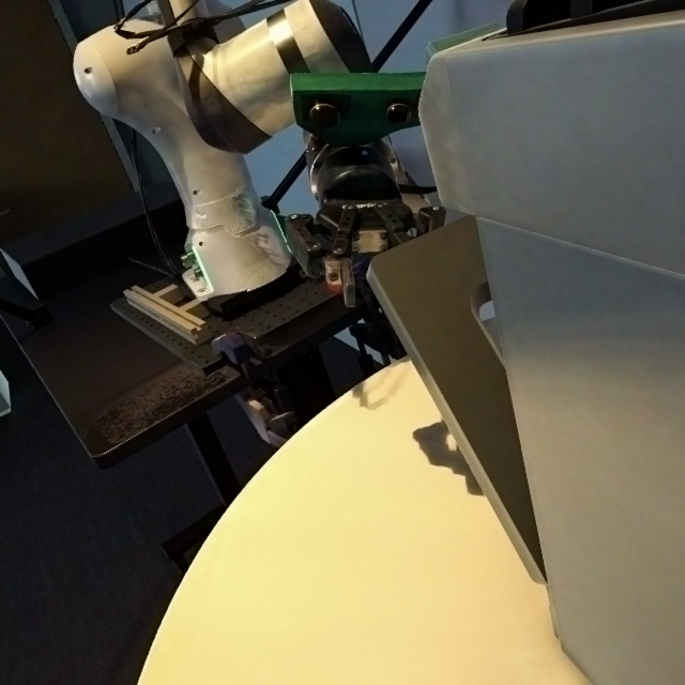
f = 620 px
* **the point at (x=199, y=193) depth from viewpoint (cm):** 89.1
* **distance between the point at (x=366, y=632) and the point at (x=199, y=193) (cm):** 65.1
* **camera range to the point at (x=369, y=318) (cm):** 95.1
